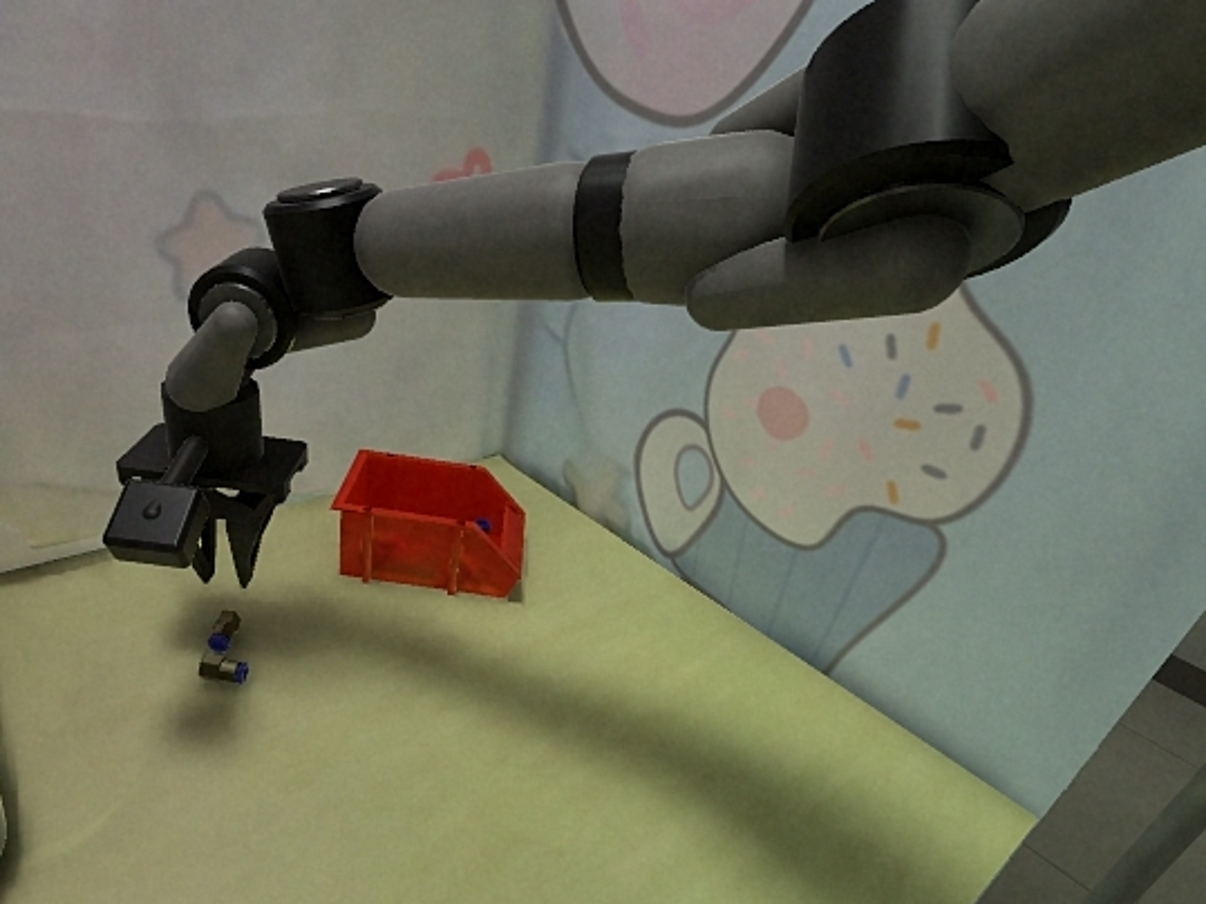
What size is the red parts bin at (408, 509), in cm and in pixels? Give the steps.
True span ≈ 16.3 cm
Opposite edges: (340, 513), (523, 537)
Span in the image = √((523 - 340)² + (537 - 513)²) = 185 px
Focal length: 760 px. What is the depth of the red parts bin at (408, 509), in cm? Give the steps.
Distance from the camera = focal length × true span / span in the image = 760 × 16.3 / 185 = 67.0 cm
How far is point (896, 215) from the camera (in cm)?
25.3
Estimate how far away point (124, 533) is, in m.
0.398
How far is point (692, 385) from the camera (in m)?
0.680
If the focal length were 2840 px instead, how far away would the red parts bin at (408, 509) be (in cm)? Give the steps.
Distance from the camera = focal length × true span / span in the image = 2840 × 16.3 / 185 = 250.2 cm
